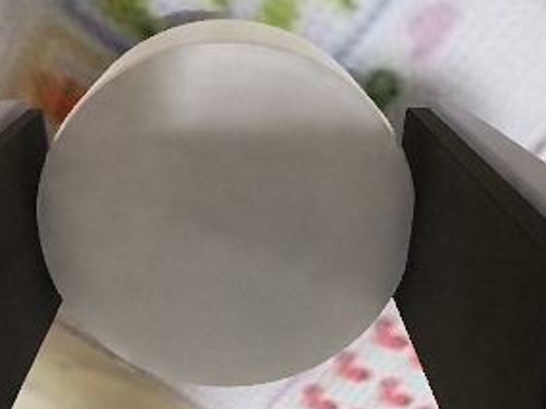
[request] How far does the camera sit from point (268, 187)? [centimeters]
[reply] 8.2 cm
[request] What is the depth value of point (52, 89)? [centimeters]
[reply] 12.8 cm
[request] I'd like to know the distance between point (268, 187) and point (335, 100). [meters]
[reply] 0.014 m
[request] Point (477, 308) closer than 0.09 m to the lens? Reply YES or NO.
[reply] YES
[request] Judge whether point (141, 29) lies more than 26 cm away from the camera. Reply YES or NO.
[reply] NO
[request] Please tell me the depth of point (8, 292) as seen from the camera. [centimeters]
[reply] 7.2 cm
